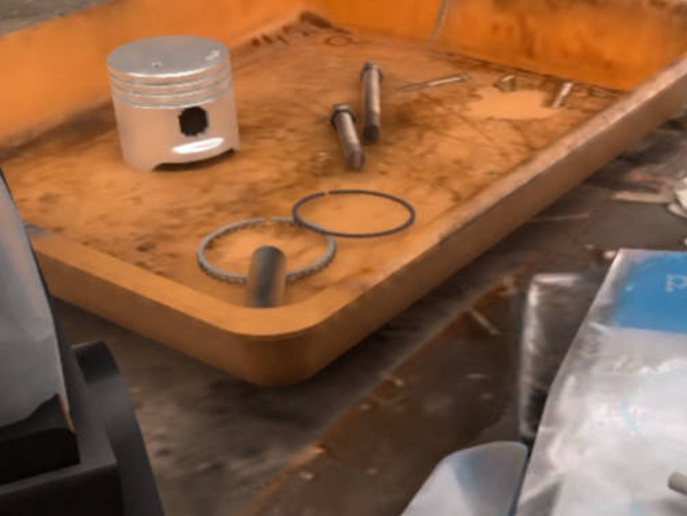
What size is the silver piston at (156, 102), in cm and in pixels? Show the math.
Physical size ≈ 5.3 cm
Endpoints: (115, 110), (232, 89)
Apparent size = √((232 − 115)² + (110 − 89)²) = 119 px
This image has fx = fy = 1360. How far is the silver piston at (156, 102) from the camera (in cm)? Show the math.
Depth = focal length × physical size / apparent size = 1360 × 5.3 / 119 = 60.6 cm
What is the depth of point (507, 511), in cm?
41.0
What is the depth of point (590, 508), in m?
0.407
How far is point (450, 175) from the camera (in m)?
0.623
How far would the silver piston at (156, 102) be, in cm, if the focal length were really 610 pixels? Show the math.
Depth = focal length × physical size / apparent size = 610 × 5.3 / 119 = 27.2 cm
